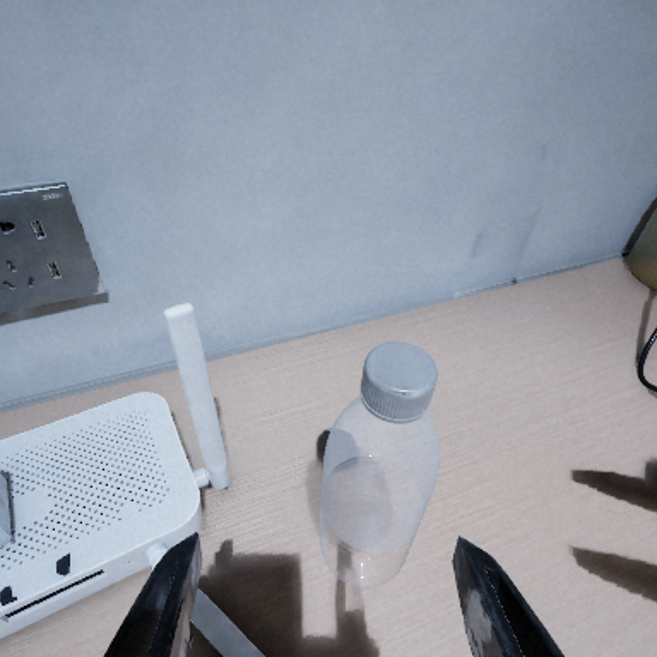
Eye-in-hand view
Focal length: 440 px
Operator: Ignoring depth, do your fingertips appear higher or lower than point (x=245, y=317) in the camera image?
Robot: The fingertips are lower in the camera image.
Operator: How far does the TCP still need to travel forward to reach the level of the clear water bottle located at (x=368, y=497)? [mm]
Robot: About 73 mm.
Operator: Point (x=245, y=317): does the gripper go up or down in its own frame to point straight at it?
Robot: Shift down.
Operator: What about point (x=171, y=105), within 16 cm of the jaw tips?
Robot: No.
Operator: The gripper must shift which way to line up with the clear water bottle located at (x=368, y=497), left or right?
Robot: Confirmed: right.
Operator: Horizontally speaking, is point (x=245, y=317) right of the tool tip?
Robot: No.
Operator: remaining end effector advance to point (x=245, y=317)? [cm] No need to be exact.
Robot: Looks like 31 cm.
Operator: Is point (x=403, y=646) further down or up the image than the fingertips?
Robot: In the image, point (x=403, y=646) appears further down.
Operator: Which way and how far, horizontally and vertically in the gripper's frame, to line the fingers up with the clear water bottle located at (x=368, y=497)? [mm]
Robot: Shift 23 mm right and 55 mm down.
